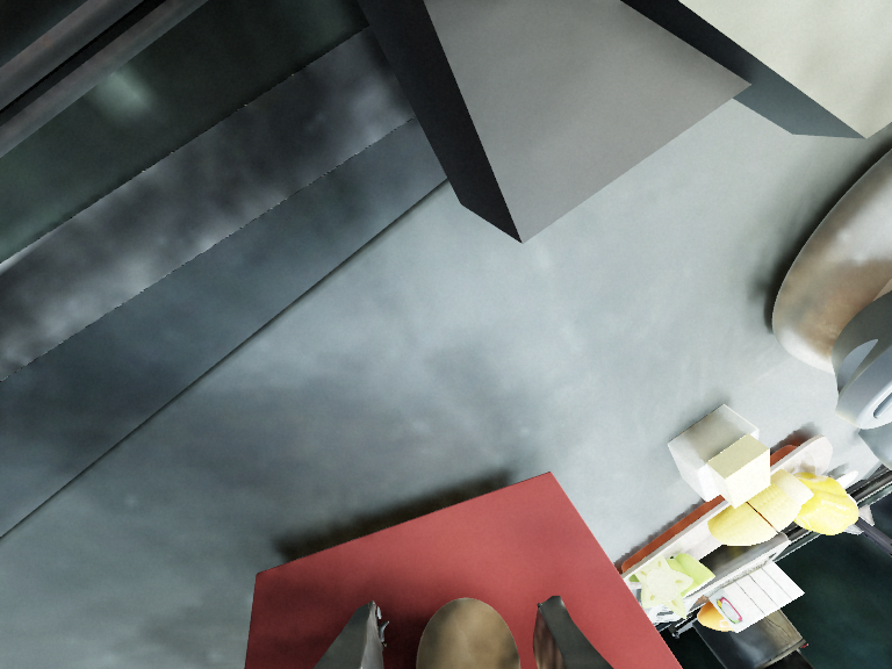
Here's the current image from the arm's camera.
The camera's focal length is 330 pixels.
Query: Measure the sideways offset of the yellow block at [753, 458] from the jaws.
Result: Right: 5.7 inches
Query: In the image from the wrist camera, what shift lines the gripper up on pixel [11, 664]?
Result: Left: 5.9 inches, down: 1.6 inches
Query: how far is the hand from the green toy vegetable at the finger tips
Result: Approximately 12.8 inches
